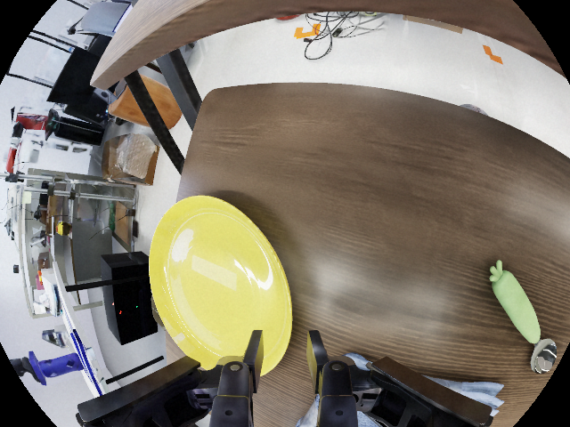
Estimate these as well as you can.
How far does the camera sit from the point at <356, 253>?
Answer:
0.146 m
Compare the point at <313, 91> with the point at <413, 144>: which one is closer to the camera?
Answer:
the point at <413, 144>
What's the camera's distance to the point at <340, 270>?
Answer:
0.150 m
